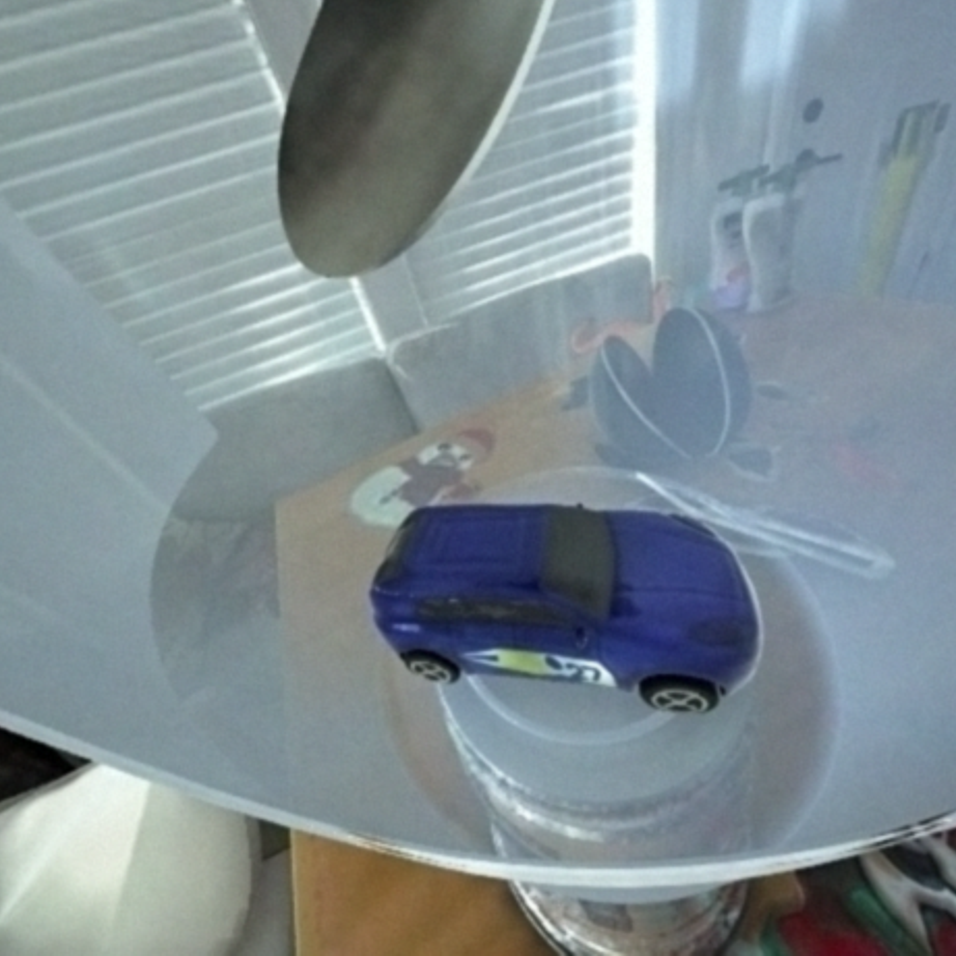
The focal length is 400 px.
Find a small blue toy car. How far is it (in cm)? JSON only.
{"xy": [689, 635], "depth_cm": 5.9}
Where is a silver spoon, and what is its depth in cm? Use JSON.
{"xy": [397, 139], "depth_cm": 4.5}
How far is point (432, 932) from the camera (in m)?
0.139
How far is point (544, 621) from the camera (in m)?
0.065
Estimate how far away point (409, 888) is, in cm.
14.9
